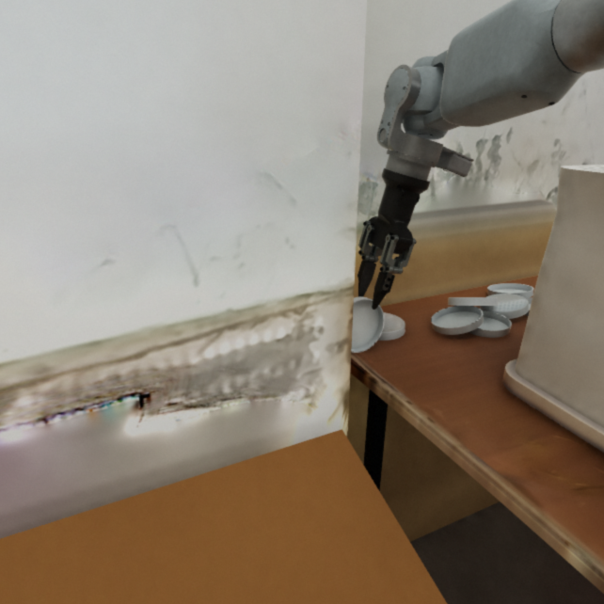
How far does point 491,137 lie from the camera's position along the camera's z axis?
1.039 meters

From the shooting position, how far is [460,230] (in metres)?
1.085

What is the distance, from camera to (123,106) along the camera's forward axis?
20.39 inches

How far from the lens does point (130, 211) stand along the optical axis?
0.553 meters

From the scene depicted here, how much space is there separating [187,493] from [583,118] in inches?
44.09

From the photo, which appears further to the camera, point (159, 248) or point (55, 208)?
point (159, 248)

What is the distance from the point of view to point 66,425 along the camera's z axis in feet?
1.975

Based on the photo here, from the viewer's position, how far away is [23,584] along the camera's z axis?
1.706 feet

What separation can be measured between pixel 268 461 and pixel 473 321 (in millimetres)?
439

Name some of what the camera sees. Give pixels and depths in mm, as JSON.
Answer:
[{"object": "lid", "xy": [465, 318], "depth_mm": 900}]

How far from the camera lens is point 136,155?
0.538 m

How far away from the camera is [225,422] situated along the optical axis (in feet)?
2.276

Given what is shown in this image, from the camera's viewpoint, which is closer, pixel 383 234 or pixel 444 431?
pixel 444 431

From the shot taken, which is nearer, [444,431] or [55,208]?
[55,208]

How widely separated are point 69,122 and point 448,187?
2.420ft

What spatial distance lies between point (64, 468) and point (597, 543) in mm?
579

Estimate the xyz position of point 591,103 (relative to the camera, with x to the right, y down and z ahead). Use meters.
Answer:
(0.639, -0.436, 1.131)

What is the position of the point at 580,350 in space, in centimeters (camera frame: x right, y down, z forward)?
(33.4, 5.8, 60.5)
